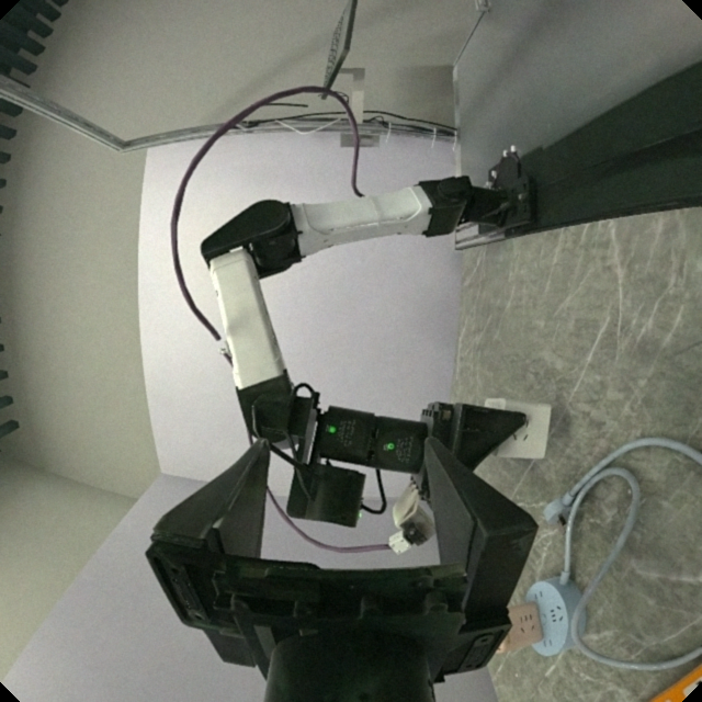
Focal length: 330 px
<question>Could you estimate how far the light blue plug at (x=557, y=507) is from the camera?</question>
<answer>around 290 mm</answer>
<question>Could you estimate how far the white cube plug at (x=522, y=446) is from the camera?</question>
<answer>around 299 mm</answer>
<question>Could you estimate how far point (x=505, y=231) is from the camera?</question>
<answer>around 504 mm</answer>
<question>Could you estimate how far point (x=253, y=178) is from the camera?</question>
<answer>around 747 mm</answer>
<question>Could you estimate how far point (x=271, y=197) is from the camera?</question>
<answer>around 759 mm</answer>
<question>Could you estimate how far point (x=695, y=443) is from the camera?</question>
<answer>around 148 mm</answer>
